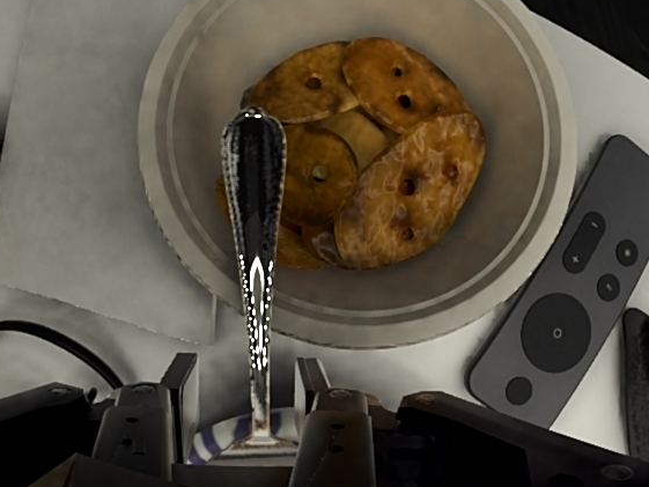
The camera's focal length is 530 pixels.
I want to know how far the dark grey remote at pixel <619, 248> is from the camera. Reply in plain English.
The depth is 21.4 cm.
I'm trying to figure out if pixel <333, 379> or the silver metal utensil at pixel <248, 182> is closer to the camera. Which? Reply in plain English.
Going with the silver metal utensil at pixel <248, 182>.
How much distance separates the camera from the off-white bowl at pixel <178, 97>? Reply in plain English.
Maybe 18.0 cm.
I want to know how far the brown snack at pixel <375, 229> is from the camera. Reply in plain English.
Around 20.6 cm.
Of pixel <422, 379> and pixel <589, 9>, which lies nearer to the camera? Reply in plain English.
Should be pixel <422, 379>.
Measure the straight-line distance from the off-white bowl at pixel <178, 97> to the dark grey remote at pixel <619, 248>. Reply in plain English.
About 19.5 cm, straight-line.
